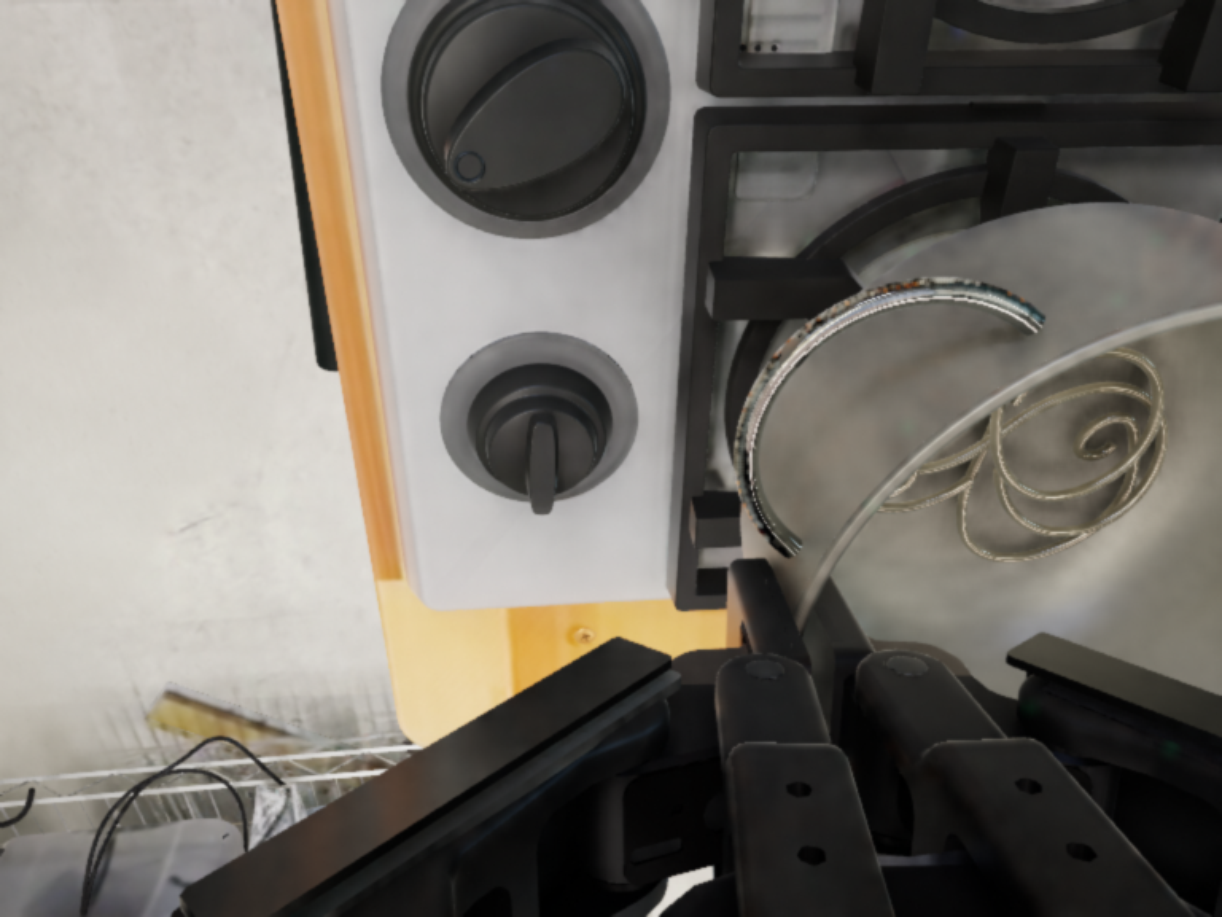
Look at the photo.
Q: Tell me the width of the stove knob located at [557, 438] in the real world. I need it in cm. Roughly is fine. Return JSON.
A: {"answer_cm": 4}
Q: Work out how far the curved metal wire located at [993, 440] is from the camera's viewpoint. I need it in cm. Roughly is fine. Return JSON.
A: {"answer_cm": 19}
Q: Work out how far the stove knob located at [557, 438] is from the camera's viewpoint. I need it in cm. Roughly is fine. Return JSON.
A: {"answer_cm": 23}
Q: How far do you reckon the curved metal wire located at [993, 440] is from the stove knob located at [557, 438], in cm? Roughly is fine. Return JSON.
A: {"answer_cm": 10}
